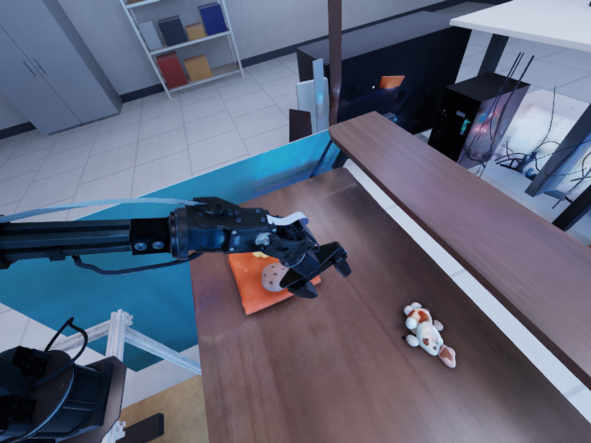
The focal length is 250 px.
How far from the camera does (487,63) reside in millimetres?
1570

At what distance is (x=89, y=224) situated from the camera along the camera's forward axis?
0.193m

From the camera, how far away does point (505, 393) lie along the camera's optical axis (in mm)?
330

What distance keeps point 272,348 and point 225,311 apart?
4.41 inches

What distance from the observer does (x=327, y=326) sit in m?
0.413

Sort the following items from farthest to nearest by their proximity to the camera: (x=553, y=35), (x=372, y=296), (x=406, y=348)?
1. (x=553, y=35)
2. (x=372, y=296)
3. (x=406, y=348)

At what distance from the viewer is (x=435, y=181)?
1.375ft

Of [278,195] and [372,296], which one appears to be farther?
[278,195]

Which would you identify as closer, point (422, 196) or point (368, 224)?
point (422, 196)

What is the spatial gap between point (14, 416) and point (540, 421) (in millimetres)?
630

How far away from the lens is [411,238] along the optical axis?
503 millimetres

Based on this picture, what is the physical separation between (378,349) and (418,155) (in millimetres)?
348

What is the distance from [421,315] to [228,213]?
32.9 centimetres

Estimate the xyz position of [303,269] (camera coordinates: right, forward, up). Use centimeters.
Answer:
(1.0, 32.1, -6.2)

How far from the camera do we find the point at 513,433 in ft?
0.999

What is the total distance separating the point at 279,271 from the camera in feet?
1.445

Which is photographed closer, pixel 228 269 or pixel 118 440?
pixel 228 269

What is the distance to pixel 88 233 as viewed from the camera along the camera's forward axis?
18.8 centimetres

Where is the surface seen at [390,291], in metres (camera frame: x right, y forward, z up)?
(0.167, 0.437, -0.124)

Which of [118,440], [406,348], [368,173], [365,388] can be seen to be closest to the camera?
[365,388]

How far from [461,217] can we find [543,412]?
258 mm

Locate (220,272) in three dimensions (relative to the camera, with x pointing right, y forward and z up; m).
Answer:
(-0.156, 0.511, -0.107)

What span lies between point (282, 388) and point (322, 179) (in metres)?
0.472
